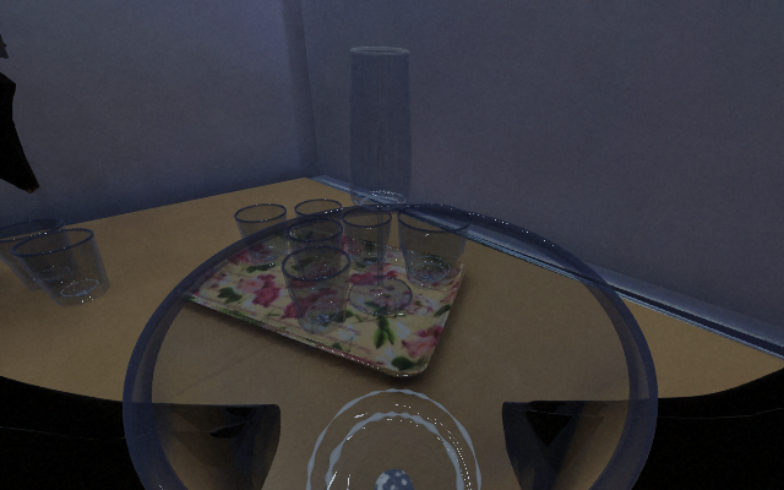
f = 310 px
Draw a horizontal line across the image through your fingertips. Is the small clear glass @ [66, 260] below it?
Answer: no
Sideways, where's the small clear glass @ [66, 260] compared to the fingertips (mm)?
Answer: left 339
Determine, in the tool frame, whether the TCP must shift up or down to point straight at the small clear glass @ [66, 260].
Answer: down
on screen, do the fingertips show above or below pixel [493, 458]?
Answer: above
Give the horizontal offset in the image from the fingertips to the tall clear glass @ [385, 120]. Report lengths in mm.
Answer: left 5
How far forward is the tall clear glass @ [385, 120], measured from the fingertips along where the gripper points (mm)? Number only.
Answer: 185
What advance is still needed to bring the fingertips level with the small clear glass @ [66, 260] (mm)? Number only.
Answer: 223
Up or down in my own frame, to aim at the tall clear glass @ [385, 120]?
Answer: up
